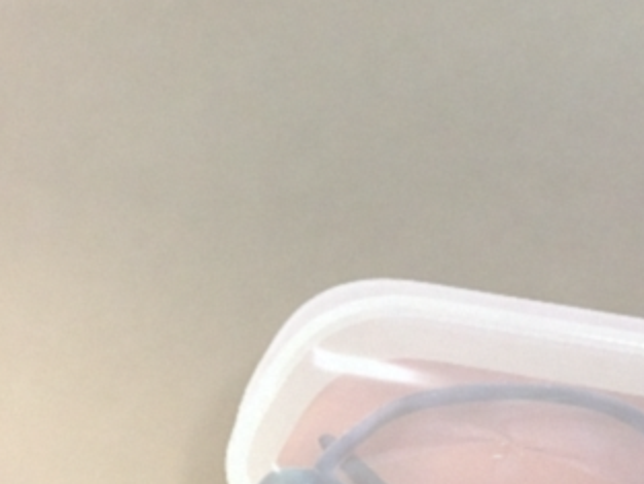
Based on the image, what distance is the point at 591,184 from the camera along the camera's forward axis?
40.5cm

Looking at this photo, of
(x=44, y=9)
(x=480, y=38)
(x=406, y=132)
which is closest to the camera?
(x=406, y=132)

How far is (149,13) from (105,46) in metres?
0.018

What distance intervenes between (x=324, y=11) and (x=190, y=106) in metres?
0.050

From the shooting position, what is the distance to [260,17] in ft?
1.560

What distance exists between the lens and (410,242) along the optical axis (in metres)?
0.395

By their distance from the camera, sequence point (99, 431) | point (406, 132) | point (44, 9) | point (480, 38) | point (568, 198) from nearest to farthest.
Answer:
point (99, 431)
point (568, 198)
point (406, 132)
point (480, 38)
point (44, 9)

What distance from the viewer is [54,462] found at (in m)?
0.352

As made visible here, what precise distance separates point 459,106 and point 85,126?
0.087 m

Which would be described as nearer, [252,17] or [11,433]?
[11,433]

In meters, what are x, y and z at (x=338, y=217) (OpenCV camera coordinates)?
(0.003, -0.005, 0.404)

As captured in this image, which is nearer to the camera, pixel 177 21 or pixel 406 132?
pixel 406 132

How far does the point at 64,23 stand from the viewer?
0.483 meters

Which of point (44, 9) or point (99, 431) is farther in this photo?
point (44, 9)

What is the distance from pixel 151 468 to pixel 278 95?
0.125m

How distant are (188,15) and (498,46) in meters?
0.081

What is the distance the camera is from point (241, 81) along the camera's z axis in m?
0.452

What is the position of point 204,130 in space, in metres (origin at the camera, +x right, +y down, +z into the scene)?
(-0.027, -0.025, 0.437)

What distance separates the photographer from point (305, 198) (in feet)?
1.348

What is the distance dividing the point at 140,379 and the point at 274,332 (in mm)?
28

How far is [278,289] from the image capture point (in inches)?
15.22

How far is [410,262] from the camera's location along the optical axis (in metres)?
0.389

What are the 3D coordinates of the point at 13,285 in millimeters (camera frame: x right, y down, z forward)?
(-64, 9, 397)
